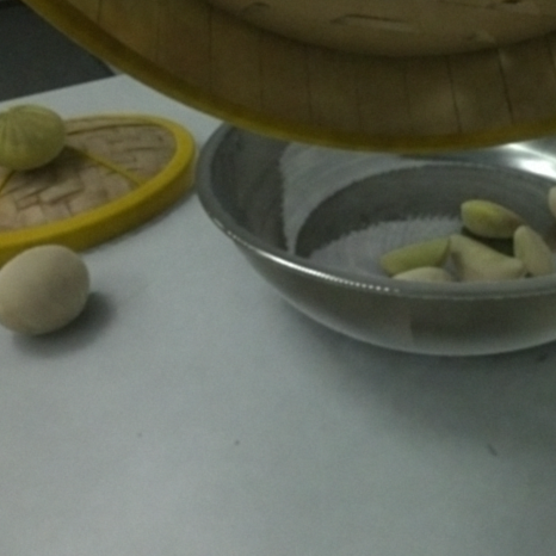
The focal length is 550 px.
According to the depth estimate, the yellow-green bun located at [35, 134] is 39.9 centimeters from the camera.
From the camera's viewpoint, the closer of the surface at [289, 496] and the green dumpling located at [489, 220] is the surface at [289, 496].
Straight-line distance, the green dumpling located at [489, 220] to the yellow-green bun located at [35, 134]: 30.7 centimeters.
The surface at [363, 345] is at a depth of 27.8 centimeters.
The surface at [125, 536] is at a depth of 22.4 centimeters.
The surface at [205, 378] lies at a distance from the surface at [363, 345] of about 7.9 centimeters.
